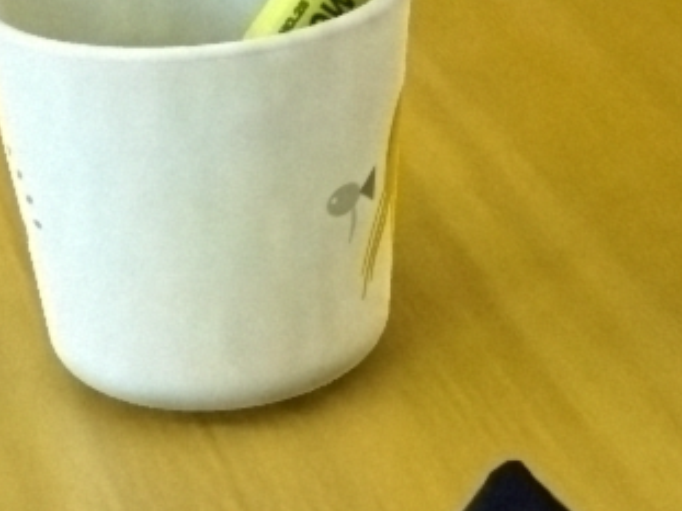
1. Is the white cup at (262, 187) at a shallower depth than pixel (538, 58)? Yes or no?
Yes
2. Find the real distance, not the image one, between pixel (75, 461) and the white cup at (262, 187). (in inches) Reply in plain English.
Around 2.9 inches.
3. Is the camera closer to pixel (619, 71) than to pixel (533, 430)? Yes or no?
No
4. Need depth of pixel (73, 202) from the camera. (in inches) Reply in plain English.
Estimated at 22.0 inches.
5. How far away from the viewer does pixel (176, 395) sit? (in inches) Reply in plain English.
Pixel (176, 395) sits about 22.7 inches away.
